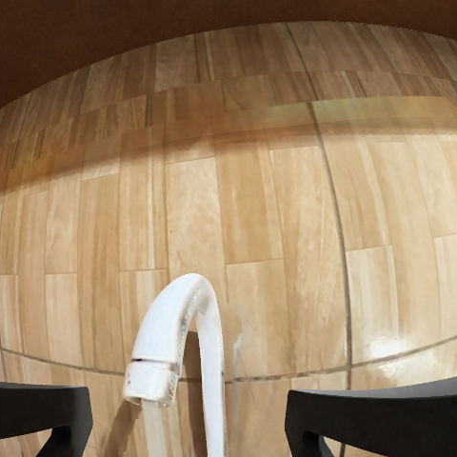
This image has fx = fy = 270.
Would the gripper still be short of the white tap spout after advancing 1.8 cm in the direction it points?
yes
Would the gripper still be short of the point at [208, 307] after advancing 30 cm in the direction it points?
no
Would the gripper still be short of the point at [166, 331] after advancing 2 cm in the direction it points?
yes
